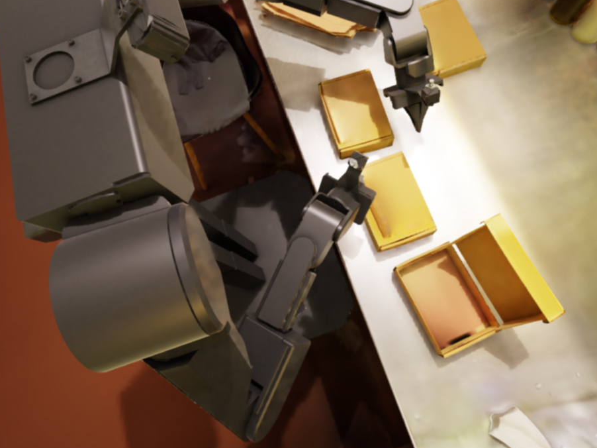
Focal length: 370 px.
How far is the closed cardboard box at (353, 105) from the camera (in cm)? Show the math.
Physical size ≈ 19.2 cm
Edge pixels: (344, 75), (367, 152)
Apparent size = √((367 − 344)² + (152 − 75)²) = 80 px
Distance = focal length × physical size / apparent size = 370 × 19.2 / 80 = 88.8 cm
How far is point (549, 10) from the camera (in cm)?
89.8
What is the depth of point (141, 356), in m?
0.301
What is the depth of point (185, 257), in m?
0.278
